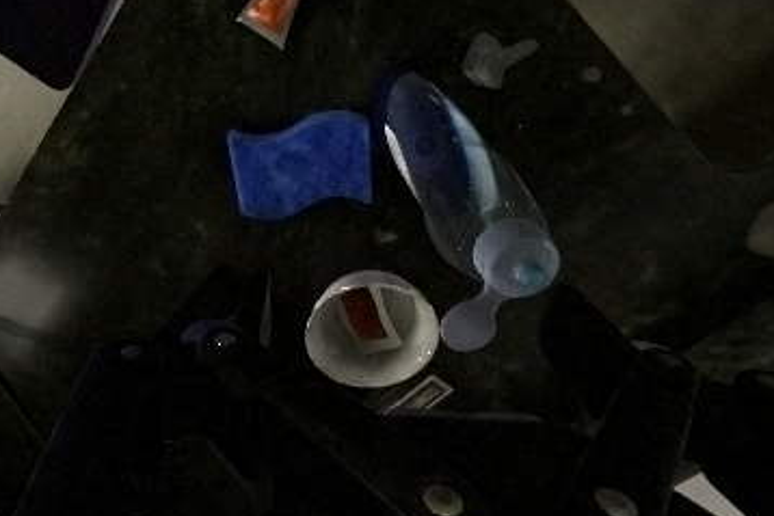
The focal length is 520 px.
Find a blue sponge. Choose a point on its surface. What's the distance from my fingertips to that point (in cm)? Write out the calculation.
Where the fingertips would meet: at (402, 286), depth: about 17.2 cm
Blue sponge: at (312, 175), depth: about 41.6 cm
Ahead = object depth - fingertip depth = 41.6 - 17.2 = 24.4 cm
Right of the fingertips: about -2.9 cm
Down from the fingertips: about -7.2 cm
Straight-line distance = sqrt(ahead^2 + right^2 + down^2) = sqrt(24.4^2 + (-2.9)^2 + (-7.2)^2) = 25.6 cm
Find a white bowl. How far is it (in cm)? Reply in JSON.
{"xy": [327, 322], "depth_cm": 49.9}
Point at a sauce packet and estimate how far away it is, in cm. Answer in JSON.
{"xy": [366, 324], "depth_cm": 50.0}
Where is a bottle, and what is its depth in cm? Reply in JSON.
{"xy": [448, 156], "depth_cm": 23.7}
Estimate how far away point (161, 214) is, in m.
0.46
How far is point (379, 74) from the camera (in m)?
0.40
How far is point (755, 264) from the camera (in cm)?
47.3
